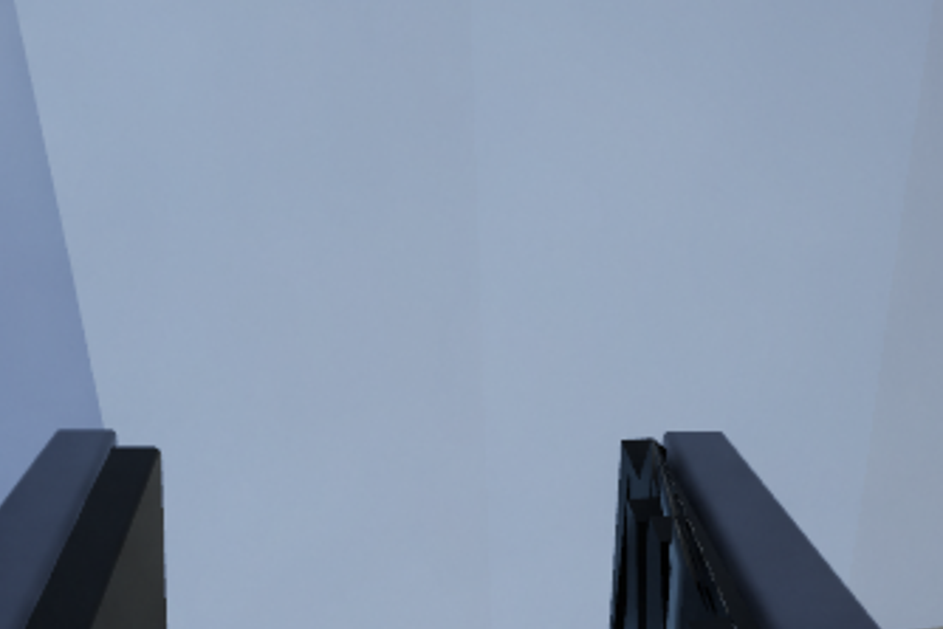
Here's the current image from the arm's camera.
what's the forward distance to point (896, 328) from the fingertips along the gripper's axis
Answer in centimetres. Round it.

about 10 cm

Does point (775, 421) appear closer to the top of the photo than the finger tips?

yes

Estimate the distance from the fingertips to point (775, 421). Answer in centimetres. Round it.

about 12 cm

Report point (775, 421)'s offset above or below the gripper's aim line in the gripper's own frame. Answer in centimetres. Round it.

3 cm down

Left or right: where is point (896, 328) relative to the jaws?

right

